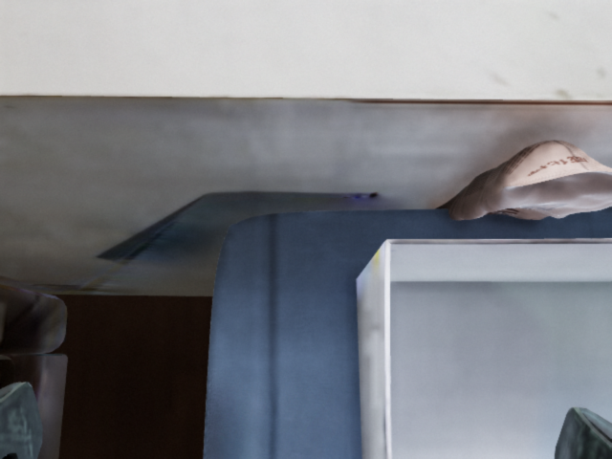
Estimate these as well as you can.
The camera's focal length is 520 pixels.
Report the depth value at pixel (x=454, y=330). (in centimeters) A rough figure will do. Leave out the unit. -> 32
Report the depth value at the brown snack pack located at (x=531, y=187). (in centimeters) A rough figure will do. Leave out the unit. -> 22
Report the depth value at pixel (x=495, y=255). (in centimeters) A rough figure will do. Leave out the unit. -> 24
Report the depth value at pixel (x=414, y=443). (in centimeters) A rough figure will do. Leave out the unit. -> 30
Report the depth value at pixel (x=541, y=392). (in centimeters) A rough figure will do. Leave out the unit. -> 31
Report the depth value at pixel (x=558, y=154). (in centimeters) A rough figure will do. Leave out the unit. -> 22
